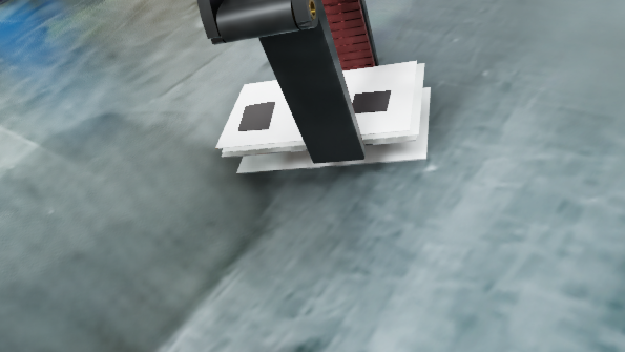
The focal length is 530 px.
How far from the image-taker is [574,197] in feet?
0.643

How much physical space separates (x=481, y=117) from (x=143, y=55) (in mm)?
256

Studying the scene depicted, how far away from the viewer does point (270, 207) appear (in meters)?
0.237

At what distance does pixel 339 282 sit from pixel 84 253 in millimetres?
129

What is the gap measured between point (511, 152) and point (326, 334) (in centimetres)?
10.6

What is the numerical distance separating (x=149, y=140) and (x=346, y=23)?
13.4 centimetres

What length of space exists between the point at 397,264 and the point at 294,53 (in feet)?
0.277

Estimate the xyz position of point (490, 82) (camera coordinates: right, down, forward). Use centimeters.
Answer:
(8.4, -4.4, 25.5)

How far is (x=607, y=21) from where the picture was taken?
263mm

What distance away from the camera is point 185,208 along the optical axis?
0.253 metres

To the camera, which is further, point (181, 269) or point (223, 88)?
point (223, 88)

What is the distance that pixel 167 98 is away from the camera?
1.094 ft

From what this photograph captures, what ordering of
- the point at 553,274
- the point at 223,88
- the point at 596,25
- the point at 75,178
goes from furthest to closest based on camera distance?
the point at 223,88 > the point at 75,178 > the point at 596,25 > the point at 553,274

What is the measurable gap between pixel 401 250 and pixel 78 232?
0.162 meters

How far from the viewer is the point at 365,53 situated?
0.252m

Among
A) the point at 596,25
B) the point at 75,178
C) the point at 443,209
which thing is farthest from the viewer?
the point at 75,178

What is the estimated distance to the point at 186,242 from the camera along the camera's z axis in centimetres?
23.6

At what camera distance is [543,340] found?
0.162m

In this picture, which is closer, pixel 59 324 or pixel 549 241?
pixel 549 241

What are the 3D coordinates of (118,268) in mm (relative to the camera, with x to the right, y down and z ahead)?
(-87, 41, 237)

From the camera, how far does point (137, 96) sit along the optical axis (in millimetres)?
347

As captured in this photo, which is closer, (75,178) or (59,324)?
(59,324)

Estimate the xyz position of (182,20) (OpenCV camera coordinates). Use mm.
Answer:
(-101, -120, 414)
